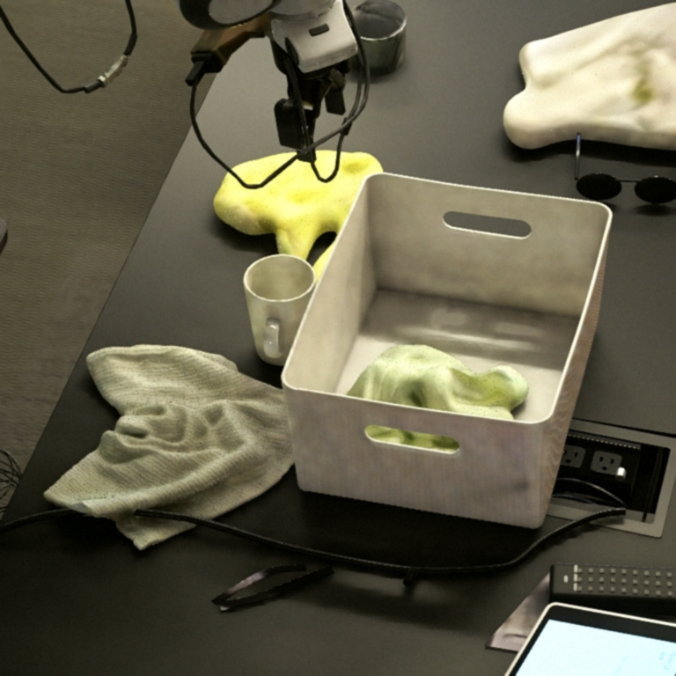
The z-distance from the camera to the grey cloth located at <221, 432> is 2.83 meters.
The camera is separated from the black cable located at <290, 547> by 2.73 meters.
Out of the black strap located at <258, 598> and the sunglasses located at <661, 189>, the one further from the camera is the sunglasses.
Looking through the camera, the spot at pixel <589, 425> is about 2.87 meters away.
